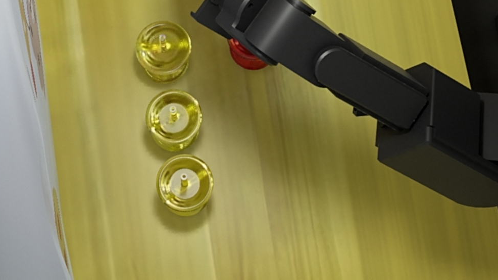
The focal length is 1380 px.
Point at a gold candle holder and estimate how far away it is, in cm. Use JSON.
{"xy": [171, 127], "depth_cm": 178.4}
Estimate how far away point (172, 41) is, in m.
1.821
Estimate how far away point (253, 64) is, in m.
1.870
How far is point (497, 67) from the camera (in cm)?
237.2
